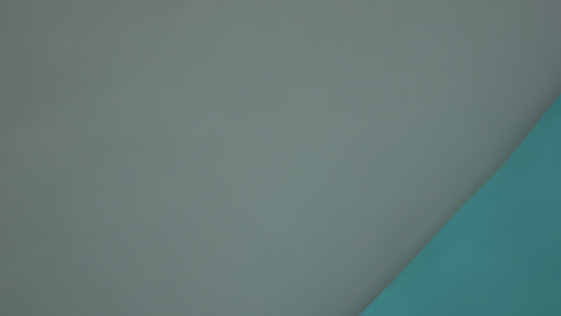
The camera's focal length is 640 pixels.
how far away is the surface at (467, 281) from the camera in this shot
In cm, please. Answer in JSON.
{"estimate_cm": 53.2}
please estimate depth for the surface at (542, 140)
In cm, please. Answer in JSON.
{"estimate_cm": 61.5}
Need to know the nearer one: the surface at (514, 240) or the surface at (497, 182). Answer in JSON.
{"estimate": "surface at (514, 240)"}
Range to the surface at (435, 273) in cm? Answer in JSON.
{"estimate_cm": 57.0}
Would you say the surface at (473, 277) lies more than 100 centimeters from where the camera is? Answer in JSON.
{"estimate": false}
